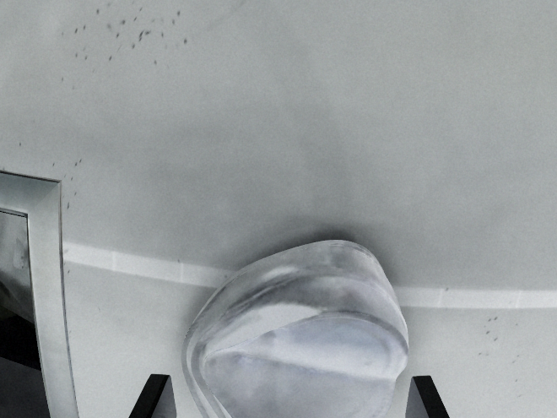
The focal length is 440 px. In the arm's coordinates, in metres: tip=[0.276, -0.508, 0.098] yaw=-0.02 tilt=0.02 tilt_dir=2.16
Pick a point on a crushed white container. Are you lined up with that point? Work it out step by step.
Crushed white container: at (319, 366)
Spot straight below the gripper: (291, 373)
Gap right in the picture ~ 0.011 m
Gap up in the picture ~ 0.001 m
Picture right, in the arm's axes = (cos(yaw), sin(yaw)) = (cos(-0.02), sin(-0.02)) = (1.000, -0.020)
Picture up, in the arm's axes = (-sin(yaw), cos(yaw)) = (0.020, 1.000)
Move = gap right * picture right + gap up * picture up = 0.011 * (1.000, -0.020) + 0.001 * (0.020, 1.000) = (0.011, 0.001) m
Target = tip + move = (0.276, -0.508) + (0.011, 0.001) = (0.287, -0.507) m
Length of the move = sqrt(0.011**2 + 0.001**2) = 0.011 m
Lined up (within 0.02 m)? 0.011 < 0.02, so yes
